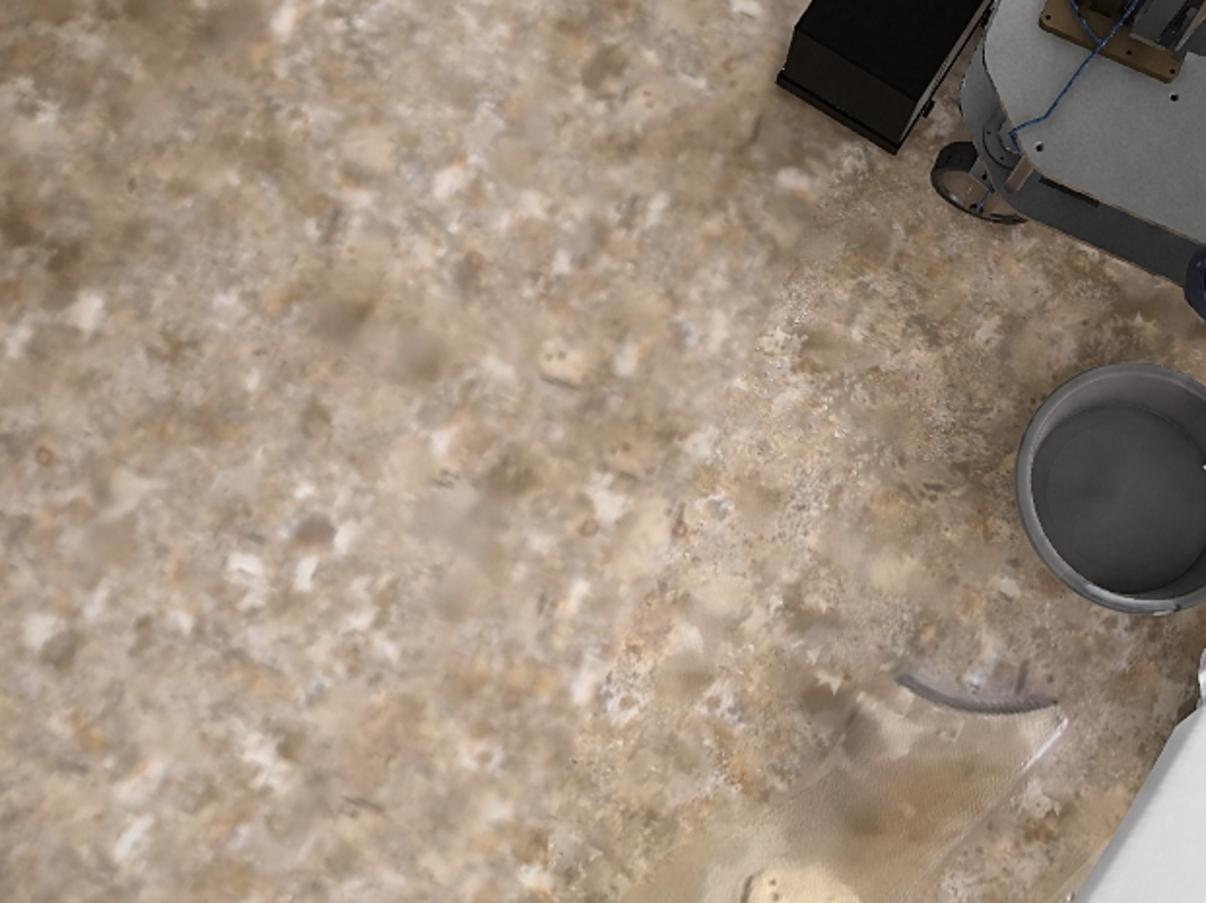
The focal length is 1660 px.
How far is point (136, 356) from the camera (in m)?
2.318
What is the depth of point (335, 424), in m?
2.318
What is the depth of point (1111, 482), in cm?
239.5
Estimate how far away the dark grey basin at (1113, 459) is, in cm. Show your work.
Actual span ≈ 35.5 cm
Edge pixels: (1110, 363), (1157, 615)
Span in pixels = √((1157 − 1110)² + (615 − 363)²) = 256 px
Distance = focal length × actual span ÷ span in pixels = 1660 × 35.5 ÷ 256 = 230.2 cm
